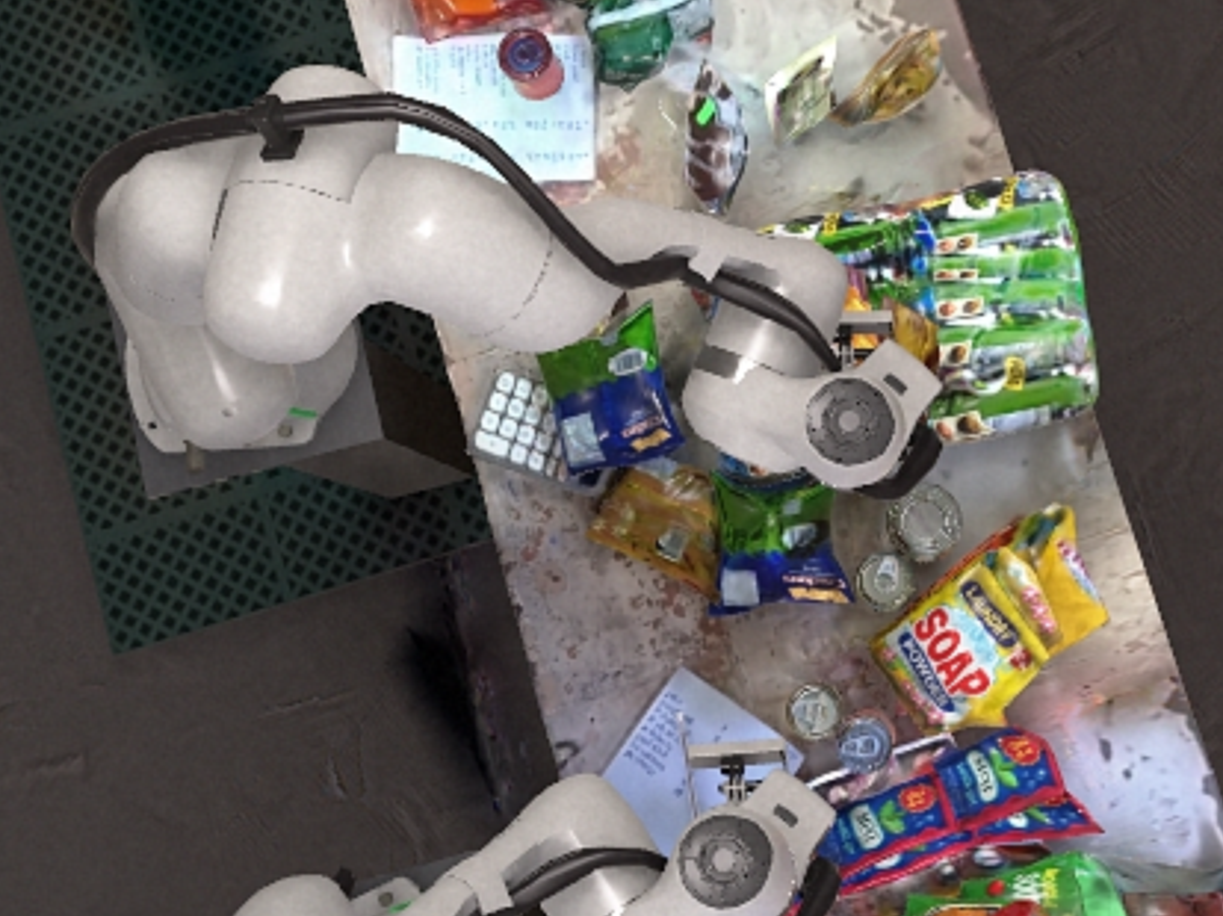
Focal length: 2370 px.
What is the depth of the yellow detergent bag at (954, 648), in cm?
216.4
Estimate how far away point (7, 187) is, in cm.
336.1
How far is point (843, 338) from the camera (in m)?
2.046
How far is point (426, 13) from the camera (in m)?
2.399
